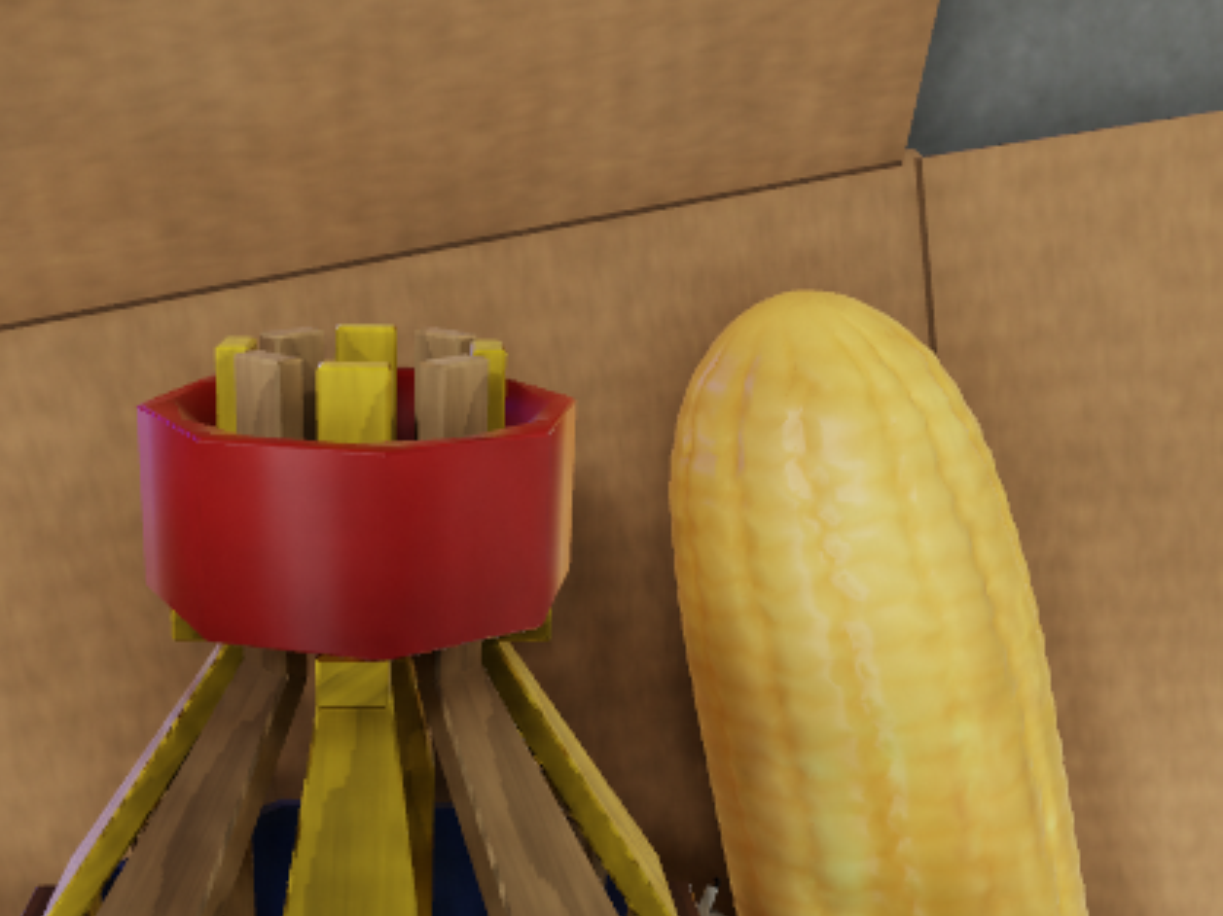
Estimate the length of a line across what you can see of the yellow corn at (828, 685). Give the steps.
Real size ≈ 3.7 cm
Edges: (695, 708), (1044, 650)
Size in the image = sqrt((1044 - 695)^2 + (708 - 650)^2) = 354 px
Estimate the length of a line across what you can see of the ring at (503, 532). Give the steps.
Real size ≈ 3.3 cm
Edges: (143, 514), (572, 514)
Size in the image = 572 - 143 = 429 px
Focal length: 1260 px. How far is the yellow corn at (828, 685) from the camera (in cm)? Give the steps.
Distance = focal length * real size / size in the image = 1260 * 3.7 / 354 = 13.2 cm
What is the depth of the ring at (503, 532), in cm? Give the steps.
Distance = focal length * real size / size in the image = 1260 * 3.3 / 429 = 9.7 cm
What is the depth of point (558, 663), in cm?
15.6
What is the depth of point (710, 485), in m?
0.131
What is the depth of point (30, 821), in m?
0.145
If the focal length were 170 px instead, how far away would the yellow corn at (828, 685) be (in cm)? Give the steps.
Distance = focal length * real size / size in the image = 170 * 3.7 / 354 = 1.8 cm
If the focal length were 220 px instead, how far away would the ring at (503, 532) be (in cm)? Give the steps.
Distance = focal length * real size / size in the image = 220 * 3.3 / 429 = 1.7 cm
